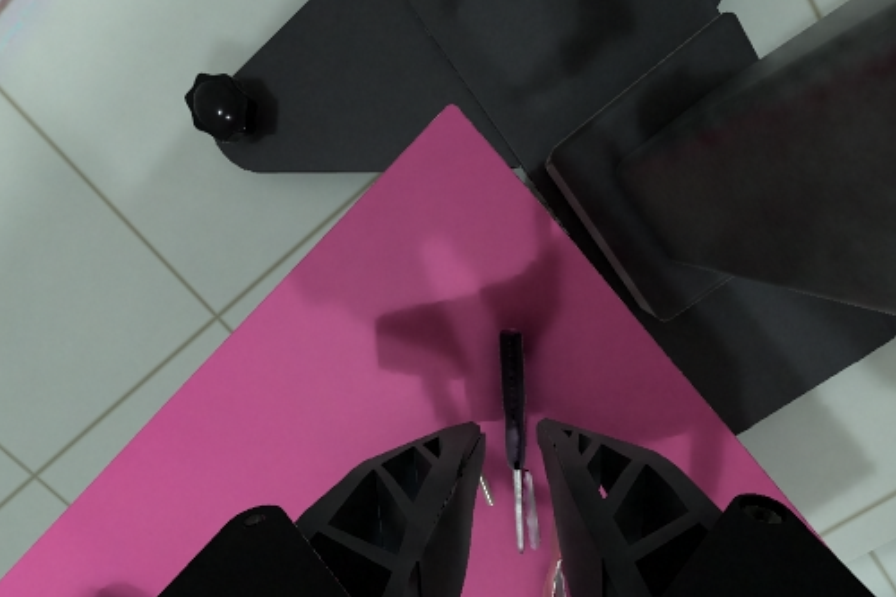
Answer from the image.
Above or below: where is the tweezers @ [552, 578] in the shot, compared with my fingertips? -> below
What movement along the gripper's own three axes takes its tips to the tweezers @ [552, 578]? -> right: 15 mm, then down: 63 mm, then forward: 14 mm
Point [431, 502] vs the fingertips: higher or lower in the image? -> lower
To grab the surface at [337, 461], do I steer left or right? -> left
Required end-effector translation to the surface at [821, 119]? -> right: 107 mm, then up: 93 mm, then forward: 53 mm
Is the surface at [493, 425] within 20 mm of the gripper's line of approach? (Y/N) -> Y
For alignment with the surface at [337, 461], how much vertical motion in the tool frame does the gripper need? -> down: 21 mm
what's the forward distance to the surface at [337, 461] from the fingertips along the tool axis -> approx. 21 mm
